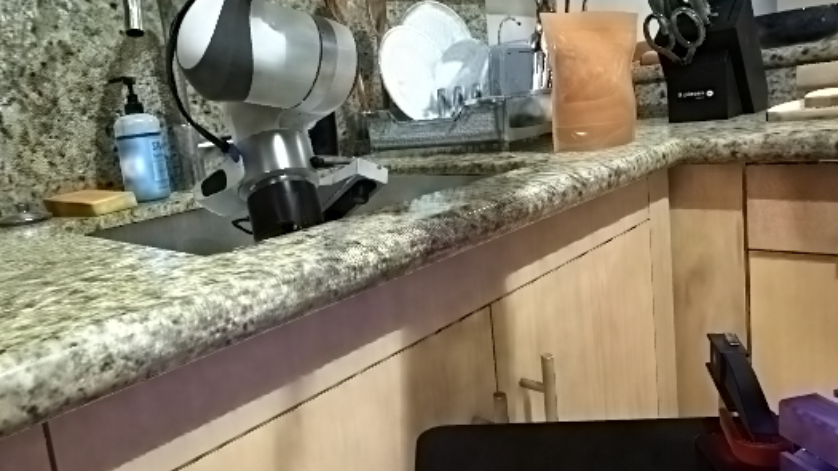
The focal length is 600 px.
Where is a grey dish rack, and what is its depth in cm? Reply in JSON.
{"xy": [514, 110], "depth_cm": 93.2}
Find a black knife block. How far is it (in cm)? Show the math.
Position in the image: (696, 91)
Edge pixels: (662, 69), (760, 50)
Size in pixels = √((760 − 662)² + (69 − 50)²) = 100 px
Actual size ≈ 18.1 cm
Depth = focal length × actual size ÷ size in pixels = 600 × 18.1 ÷ 100 = 108.6 cm
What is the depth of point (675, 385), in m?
0.940
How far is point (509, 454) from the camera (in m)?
0.353
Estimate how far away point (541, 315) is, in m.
0.654
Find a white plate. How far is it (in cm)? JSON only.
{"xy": [403, 64], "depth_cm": 113.6}
